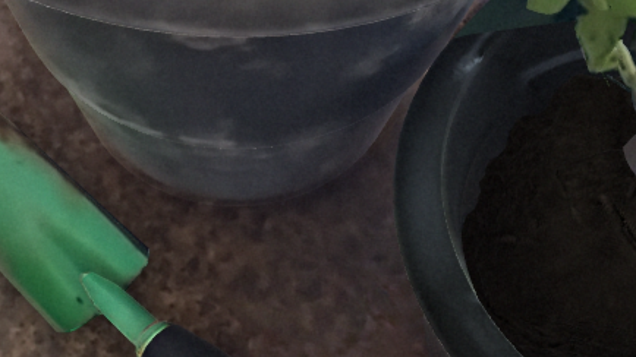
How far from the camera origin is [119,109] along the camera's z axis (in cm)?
36.9

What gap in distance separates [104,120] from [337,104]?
0.107 metres

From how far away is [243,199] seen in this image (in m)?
0.453

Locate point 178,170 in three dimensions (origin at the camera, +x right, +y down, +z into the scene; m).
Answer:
(-0.061, -0.003, 0.424)

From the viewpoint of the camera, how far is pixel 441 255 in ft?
1.018

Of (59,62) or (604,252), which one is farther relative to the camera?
(59,62)

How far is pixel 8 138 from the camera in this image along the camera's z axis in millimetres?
454

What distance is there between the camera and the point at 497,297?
0.370 m

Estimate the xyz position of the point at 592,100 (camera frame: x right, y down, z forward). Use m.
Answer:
(0.097, -0.028, 0.359)

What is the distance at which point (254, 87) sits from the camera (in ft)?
1.083

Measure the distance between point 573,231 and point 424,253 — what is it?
5.7cm

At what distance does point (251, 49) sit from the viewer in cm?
30.4

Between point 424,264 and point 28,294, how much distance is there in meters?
0.194

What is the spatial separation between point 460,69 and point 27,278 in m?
0.211

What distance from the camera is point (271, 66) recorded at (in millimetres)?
317
